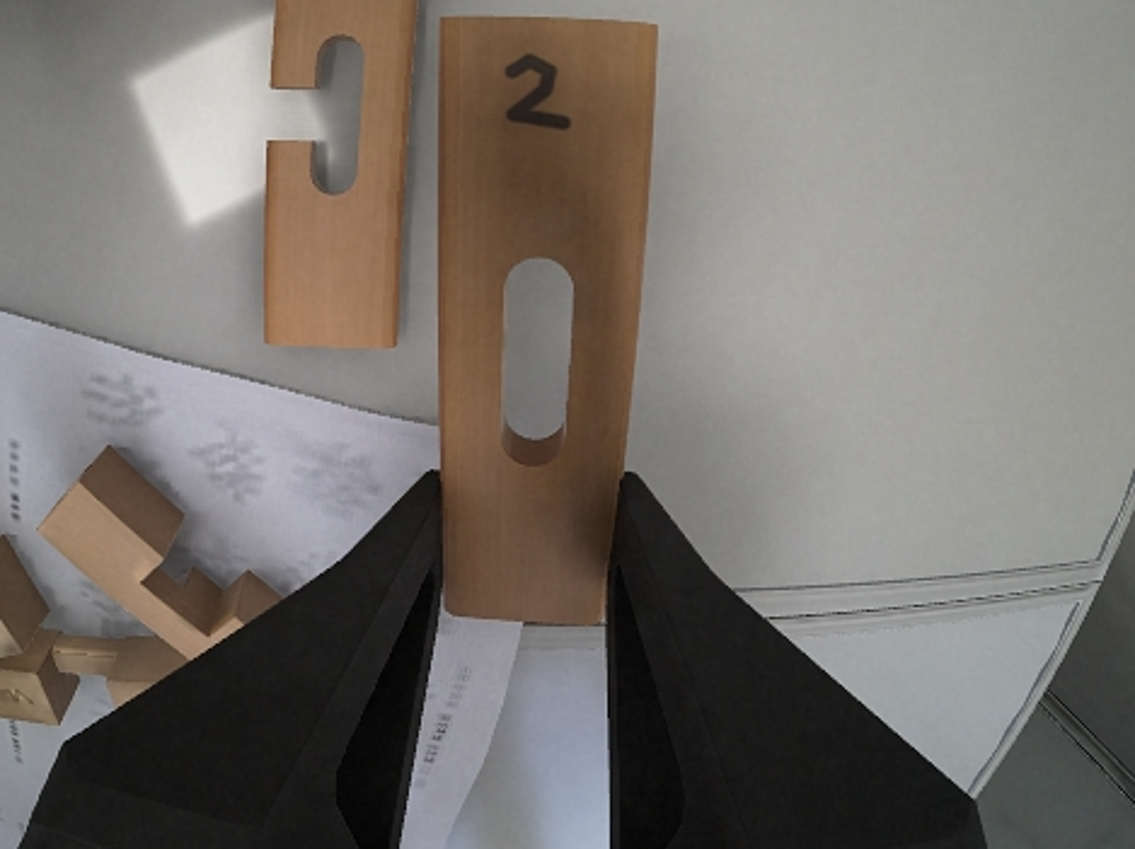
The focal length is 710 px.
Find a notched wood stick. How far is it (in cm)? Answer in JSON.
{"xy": [124, 538], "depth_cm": 13.2}
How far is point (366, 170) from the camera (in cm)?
13.0
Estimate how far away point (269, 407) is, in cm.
14.9
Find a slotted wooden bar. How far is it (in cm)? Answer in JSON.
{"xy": [565, 199], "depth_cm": 8.7}
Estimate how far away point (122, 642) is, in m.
0.158
